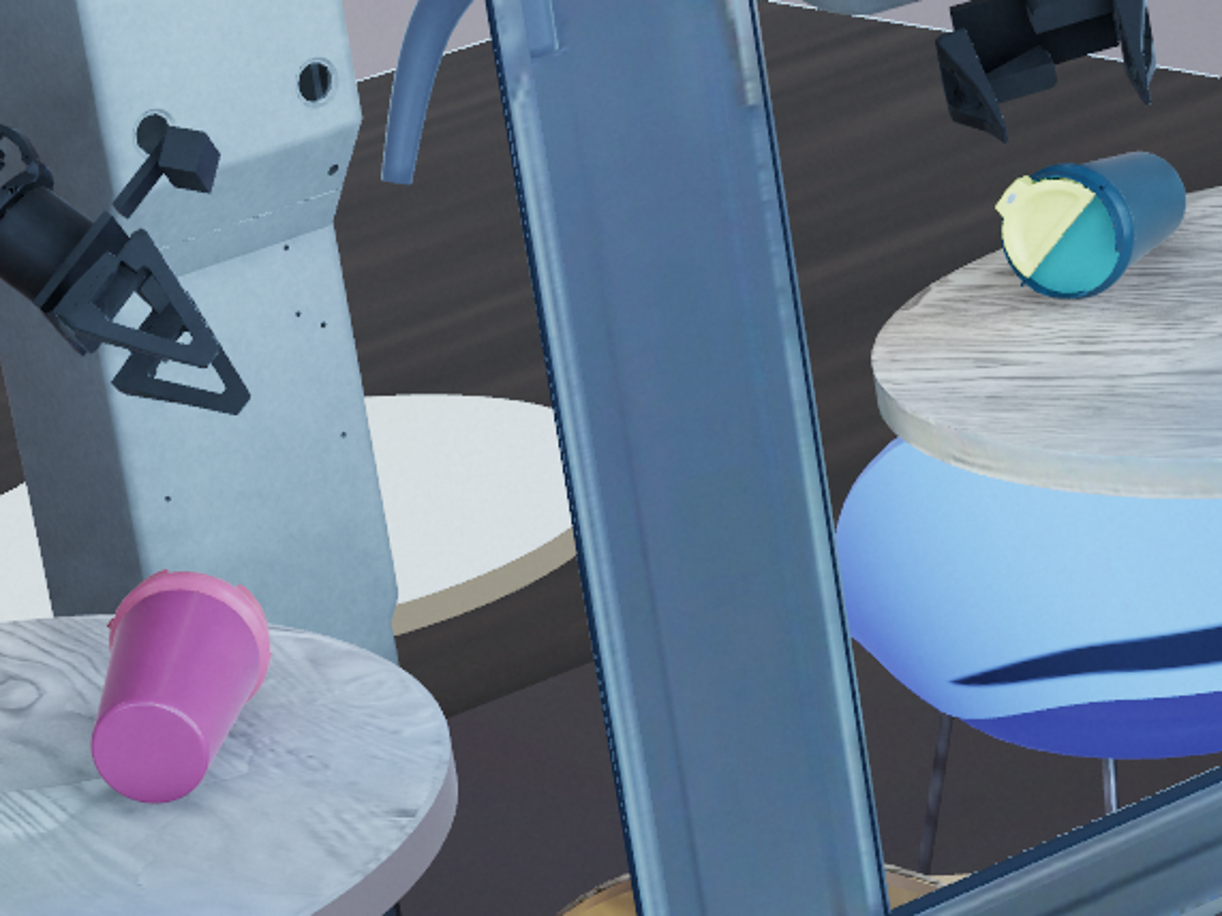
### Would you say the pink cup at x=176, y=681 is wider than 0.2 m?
No

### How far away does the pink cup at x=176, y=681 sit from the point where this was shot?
Around 2.56 m

